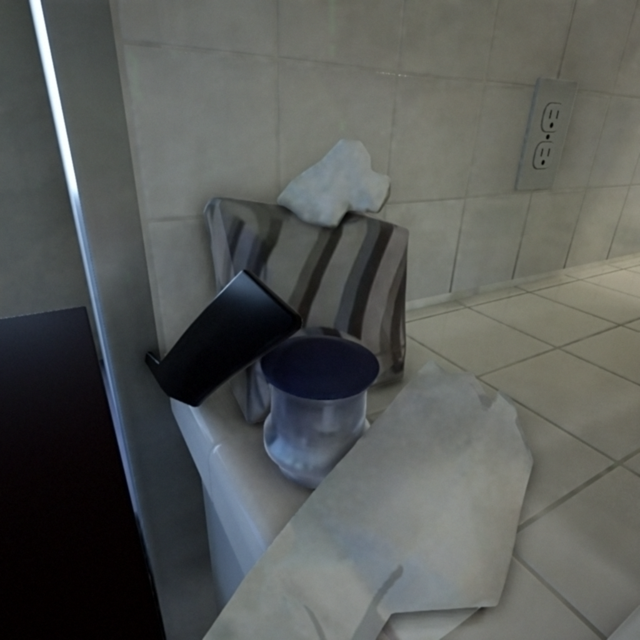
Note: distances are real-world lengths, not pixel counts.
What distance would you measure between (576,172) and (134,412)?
22.76 inches

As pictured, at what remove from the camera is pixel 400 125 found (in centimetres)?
38.7

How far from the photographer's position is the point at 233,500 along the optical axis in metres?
0.23

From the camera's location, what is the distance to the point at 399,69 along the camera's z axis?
36.5 cm

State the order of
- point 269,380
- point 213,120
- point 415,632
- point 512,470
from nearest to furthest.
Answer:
point 415,632
point 269,380
point 512,470
point 213,120

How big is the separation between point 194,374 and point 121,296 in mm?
106

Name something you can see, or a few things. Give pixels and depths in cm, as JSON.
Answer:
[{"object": "black slab", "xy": [242, 327], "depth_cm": 21.5}, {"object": "white paper sheet", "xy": [454, 445], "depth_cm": 23.2}]

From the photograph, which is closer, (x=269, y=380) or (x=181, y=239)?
(x=269, y=380)

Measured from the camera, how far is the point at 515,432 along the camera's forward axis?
0.26 metres

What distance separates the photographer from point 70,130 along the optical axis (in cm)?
26.8

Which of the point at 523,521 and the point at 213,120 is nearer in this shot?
the point at 523,521

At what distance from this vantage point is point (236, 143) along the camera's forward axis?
0.32 metres

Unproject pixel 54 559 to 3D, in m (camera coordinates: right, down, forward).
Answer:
(-0.273, 0.245, 0.441)

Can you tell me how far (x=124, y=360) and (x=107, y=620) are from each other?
24.7 cm

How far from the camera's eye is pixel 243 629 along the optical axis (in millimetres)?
147

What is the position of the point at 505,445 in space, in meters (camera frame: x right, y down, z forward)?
(0.106, 0.072, 0.244)

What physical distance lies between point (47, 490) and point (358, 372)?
1.632 ft

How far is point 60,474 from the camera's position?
54.5 cm
